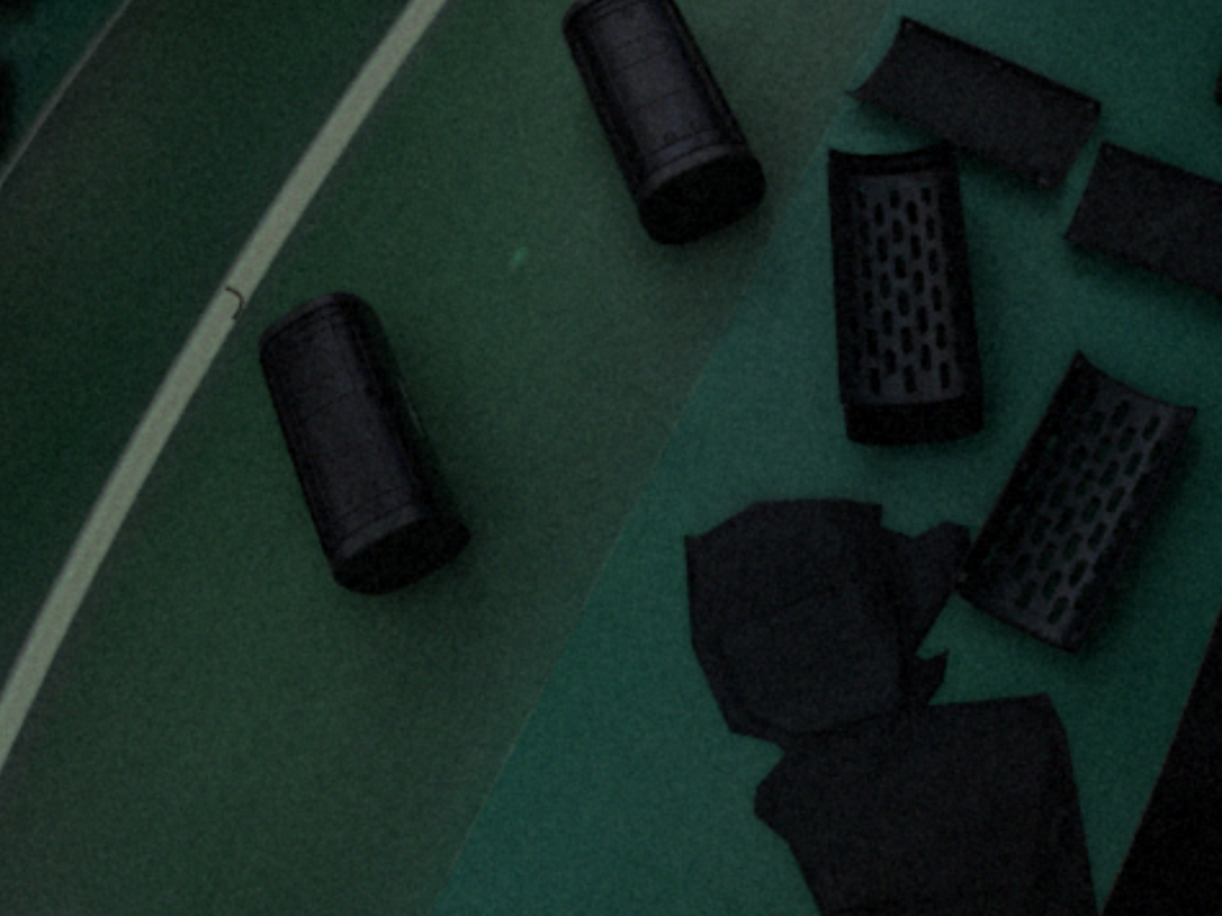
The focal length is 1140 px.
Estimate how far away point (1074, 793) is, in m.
0.646
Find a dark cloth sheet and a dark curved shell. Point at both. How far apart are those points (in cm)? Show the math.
Dark cloth sheet: pixel (837, 587), depth: about 72.6 cm
Dark curved shell: pixel (999, 605), depth: about 69.7 cm
Offset across the image: about 10.2 cm
Depth offset = 72.6 - 69.7 = 2.9 cm
Total distance = sqrt(offset across the image^2 + depth offset^2) = sqrt(10.2^2 + 2.9^2) = 10.6 cm
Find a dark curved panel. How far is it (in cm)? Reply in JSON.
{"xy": [984, 124], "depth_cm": 86.6}
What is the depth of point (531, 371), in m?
0.846
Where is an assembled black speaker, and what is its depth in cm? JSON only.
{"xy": [361, 448], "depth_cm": 74.4}
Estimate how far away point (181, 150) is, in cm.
102.3
